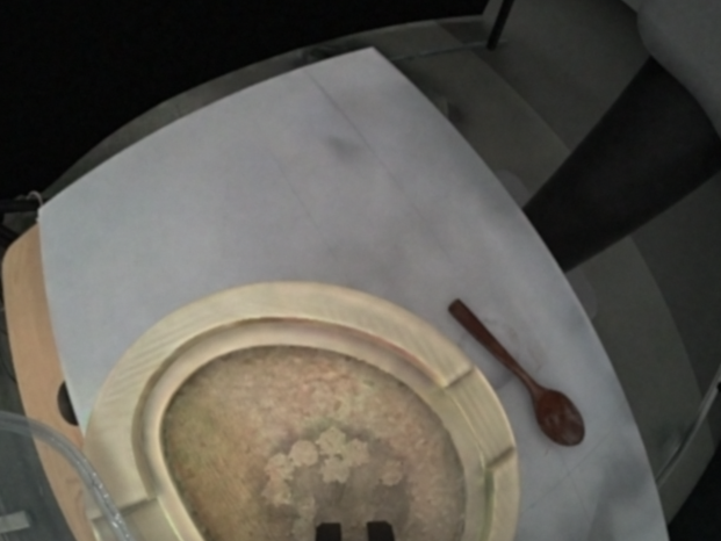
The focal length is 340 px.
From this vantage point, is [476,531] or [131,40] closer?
[476,531]

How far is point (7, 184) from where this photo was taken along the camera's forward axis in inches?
33.52

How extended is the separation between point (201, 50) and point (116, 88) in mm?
365

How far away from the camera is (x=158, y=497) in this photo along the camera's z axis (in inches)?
4.09

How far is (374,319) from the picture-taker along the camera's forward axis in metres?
0.131

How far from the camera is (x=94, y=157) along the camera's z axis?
1.081 metres

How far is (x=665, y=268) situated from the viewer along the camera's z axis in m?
1.162

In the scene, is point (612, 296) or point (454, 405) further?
point (612, 296)

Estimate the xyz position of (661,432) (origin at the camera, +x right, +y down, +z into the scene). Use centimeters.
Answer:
(123.3, 62.4, 90.6)

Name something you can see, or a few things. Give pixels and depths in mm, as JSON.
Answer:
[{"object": "brown wooden spoon", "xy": [557, 406], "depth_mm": 267}]

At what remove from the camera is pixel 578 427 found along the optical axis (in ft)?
0.826

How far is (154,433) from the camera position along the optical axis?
11.3 cm

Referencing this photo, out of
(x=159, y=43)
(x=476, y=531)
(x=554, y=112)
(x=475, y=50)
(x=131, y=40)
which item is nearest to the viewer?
(x=476, y=531)

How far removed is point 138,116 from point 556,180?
4.950 feet

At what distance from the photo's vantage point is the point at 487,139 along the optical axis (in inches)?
49.31

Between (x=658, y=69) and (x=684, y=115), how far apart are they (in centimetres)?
4.8

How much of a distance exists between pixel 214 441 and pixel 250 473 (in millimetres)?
20

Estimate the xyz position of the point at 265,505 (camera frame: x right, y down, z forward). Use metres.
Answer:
(-0.038, 0.099, 0.117)
